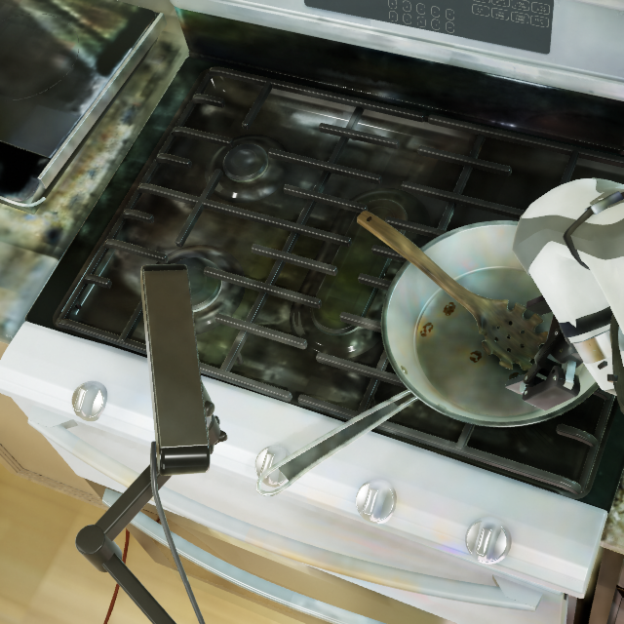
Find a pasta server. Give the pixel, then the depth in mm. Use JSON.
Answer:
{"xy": [493, 313], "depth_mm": 1283}

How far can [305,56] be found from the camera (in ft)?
5.032

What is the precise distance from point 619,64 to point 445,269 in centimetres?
31.0

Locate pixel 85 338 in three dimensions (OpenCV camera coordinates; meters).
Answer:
(-0.286, 0.034, 1.408)

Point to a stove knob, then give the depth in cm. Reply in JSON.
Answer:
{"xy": [487, 545], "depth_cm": 116.6}

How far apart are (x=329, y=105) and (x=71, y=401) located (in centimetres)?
54.7

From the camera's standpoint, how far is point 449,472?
1.235 meters

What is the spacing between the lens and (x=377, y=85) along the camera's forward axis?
4.996 feet

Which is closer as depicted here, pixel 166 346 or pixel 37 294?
pixel 166 346

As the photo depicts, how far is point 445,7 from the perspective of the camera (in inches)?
52.51

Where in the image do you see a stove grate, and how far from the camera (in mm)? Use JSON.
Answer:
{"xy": [442, 228], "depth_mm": 1402}

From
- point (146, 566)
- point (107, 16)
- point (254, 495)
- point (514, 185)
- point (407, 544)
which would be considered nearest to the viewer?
point (407, 544)

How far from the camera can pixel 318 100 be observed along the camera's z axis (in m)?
1.567

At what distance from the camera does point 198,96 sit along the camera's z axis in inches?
61.97

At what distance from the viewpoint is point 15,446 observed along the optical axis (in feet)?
6.706

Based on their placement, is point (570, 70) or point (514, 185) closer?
point (570, 70)

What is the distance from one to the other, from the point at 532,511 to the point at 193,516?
15.78 inches

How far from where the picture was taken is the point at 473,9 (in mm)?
1318

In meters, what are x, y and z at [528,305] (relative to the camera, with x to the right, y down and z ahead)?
(0.229, -0.007, 1.179)
